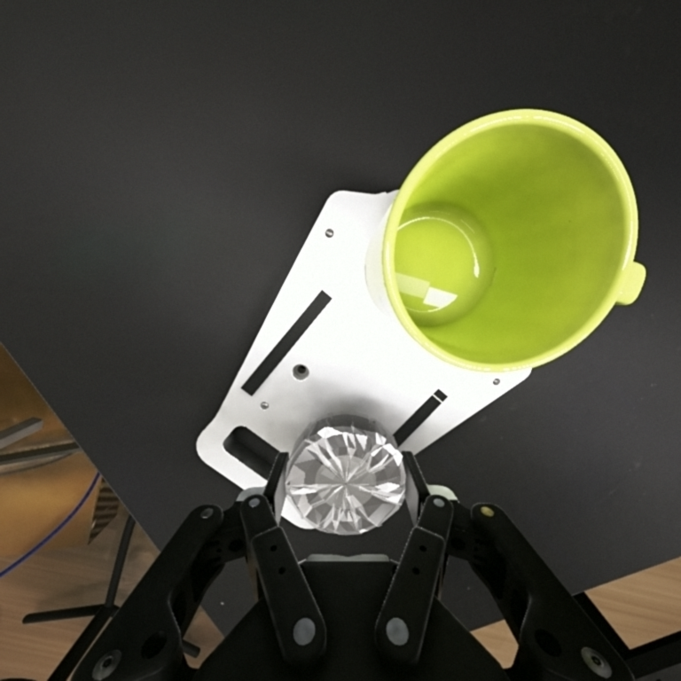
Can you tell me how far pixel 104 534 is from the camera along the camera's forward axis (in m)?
1.095

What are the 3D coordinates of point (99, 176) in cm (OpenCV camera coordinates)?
(-16.9, -11.5, 19.3)

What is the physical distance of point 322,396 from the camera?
207 millimetres

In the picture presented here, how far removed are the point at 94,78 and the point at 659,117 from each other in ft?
1.240

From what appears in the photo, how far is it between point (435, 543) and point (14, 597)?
6.685 ft

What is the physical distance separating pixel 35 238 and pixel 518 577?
34.1 centimetres

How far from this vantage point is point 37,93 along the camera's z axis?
0.181 meters

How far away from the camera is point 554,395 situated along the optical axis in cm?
22.7

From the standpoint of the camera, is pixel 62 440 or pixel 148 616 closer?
pixel 148 616

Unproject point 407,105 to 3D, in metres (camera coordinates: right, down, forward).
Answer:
(0.045, -0.158, 0.184)

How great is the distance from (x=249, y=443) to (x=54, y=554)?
1600 mm

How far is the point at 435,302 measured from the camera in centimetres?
18.4

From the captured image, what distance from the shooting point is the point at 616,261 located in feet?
0.312

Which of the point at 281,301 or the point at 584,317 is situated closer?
the point at 584,317

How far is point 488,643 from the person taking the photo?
1216mm

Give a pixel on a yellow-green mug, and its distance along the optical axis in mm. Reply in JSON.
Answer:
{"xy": [547, 214], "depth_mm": 119}

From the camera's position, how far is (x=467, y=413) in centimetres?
21.0

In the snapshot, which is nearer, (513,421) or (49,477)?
(513,421)
